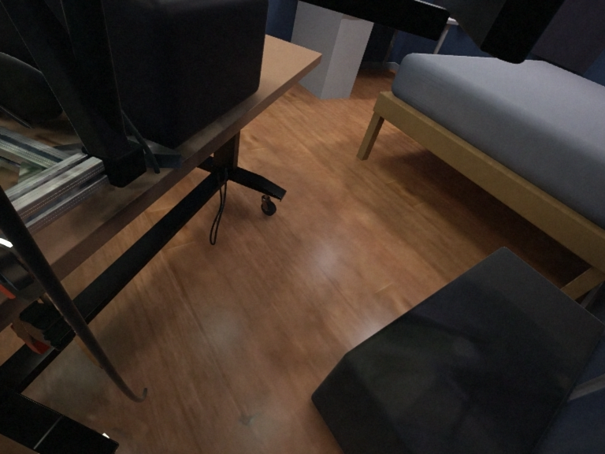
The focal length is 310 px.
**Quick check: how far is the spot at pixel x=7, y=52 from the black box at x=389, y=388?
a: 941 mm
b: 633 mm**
a

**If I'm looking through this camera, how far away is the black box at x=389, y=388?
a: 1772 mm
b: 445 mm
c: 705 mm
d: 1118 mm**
c

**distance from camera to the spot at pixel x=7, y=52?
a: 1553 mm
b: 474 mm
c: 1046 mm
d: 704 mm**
b

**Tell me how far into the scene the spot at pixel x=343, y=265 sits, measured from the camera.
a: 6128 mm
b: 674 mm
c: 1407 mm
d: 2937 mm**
c

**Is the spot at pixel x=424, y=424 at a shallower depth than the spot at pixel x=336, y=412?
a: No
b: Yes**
b

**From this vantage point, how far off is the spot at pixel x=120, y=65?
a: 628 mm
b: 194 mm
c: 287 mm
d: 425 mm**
d

